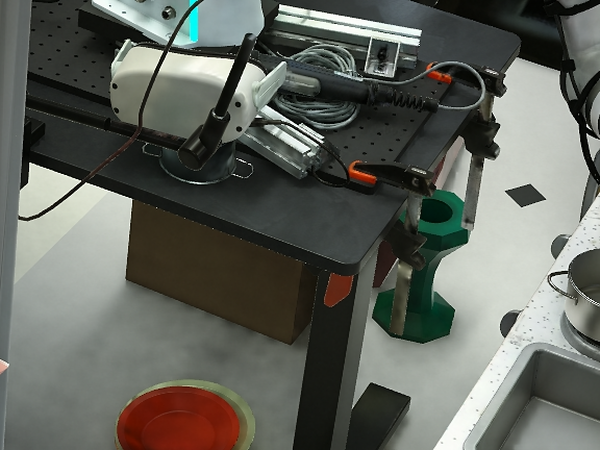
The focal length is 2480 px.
From the camera's point of view, is the silver pot located at (599, 288) or the surface at (32, 329) farther away?
the surface at (32, 329)
Depth-wise, which is further back, the surface at (558, 130) or the surface at (453, 54)?
the surface at (558, 130)
Which is the more distant of the surface at (180, 315) and the grey cable located at (315, 56)?
the surface at (180, 315)
i need the depth for the pale green plate located at (249, 428)
about 365cm
Tell me whether the surface at (572, 180) is closer to the camera than the surface at (578, 352). (Y/N)
N
How far away does the surface at (114, 183) sit from the point where this was shot?
about 300cm
